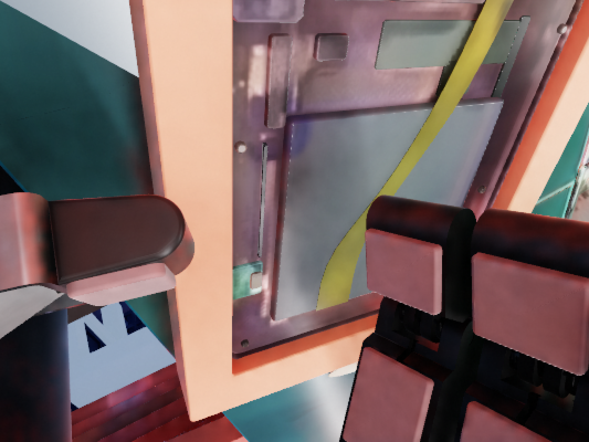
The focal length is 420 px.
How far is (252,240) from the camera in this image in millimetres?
195

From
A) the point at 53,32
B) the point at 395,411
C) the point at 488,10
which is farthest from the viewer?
the point at 488,10

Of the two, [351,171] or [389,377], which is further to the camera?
[351,171]

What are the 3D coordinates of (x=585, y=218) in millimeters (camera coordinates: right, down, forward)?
(239, -2, 345)

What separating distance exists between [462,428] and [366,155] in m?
0.12

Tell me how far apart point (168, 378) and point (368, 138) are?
703 millimetres

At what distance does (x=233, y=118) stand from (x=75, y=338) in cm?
75.5

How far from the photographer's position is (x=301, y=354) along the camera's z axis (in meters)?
0.25

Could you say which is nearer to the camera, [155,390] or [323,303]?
[323,303]

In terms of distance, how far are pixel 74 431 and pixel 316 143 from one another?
746mm

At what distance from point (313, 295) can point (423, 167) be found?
0.09 m

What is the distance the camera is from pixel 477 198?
252mm

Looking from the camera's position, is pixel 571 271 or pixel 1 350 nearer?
pixel 571 271

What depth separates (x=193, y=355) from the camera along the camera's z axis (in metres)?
0.21

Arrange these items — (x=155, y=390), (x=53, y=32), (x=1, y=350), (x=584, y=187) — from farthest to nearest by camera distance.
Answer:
(x=155, y=390) > (x=584, y=187) > (x=1, y=350) > (x=53, y=32)

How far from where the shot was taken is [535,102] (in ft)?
0.72

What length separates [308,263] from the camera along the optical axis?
0.21 meters

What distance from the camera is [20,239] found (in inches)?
3.32

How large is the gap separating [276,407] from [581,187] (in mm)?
303

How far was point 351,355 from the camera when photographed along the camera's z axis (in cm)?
27.4

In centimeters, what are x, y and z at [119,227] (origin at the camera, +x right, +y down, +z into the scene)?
(-3.8, 0.1, 9.3)

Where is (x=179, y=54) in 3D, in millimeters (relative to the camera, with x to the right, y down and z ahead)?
(-33, -48, 123)

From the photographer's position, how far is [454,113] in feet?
0.64
